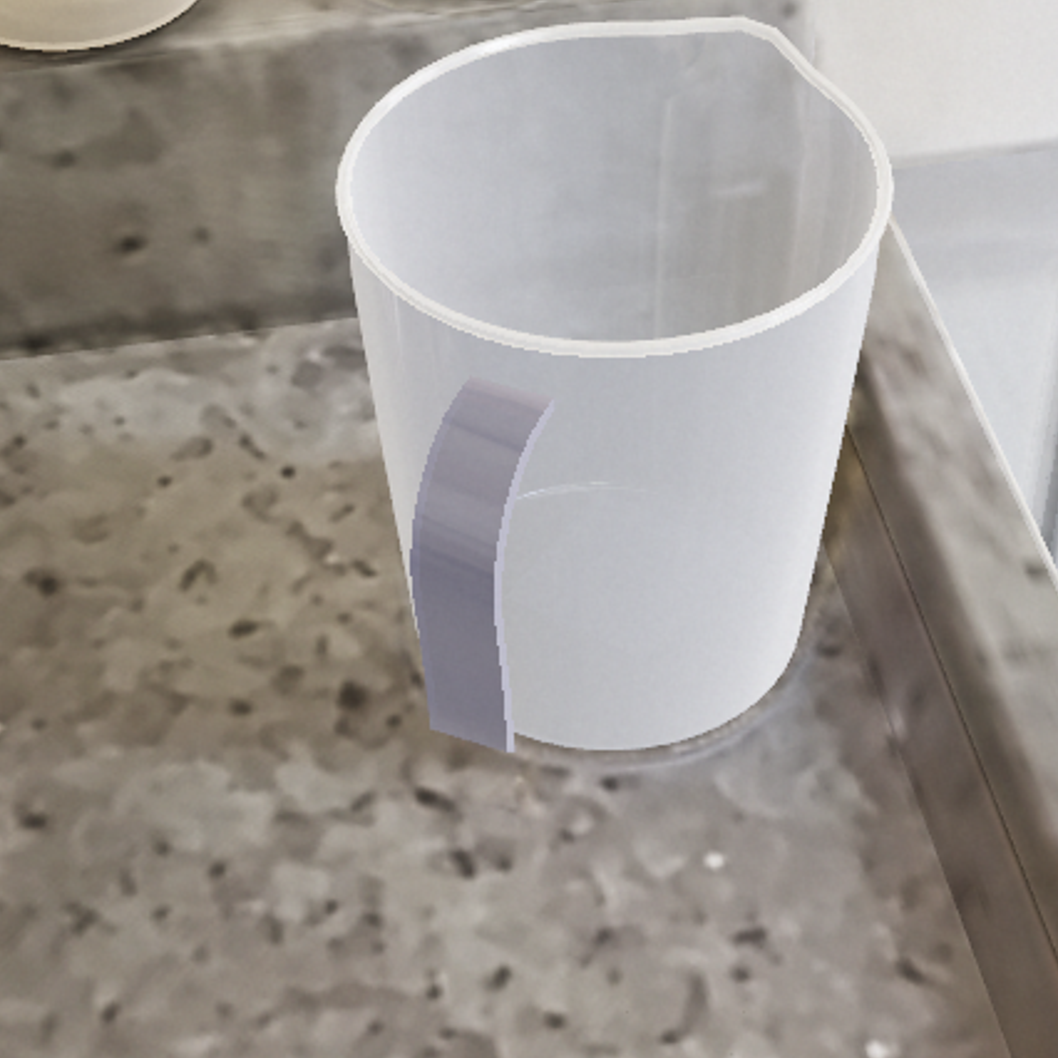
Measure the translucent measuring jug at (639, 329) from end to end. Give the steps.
True size ≈ 12.8 cm
Edges: (585, 22), (710, 729)
Size in pixels = √((710 - 585)² + (729 - 22)²) = 718 px
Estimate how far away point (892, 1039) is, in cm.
40.3
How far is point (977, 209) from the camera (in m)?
0.63
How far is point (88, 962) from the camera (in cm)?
42.2
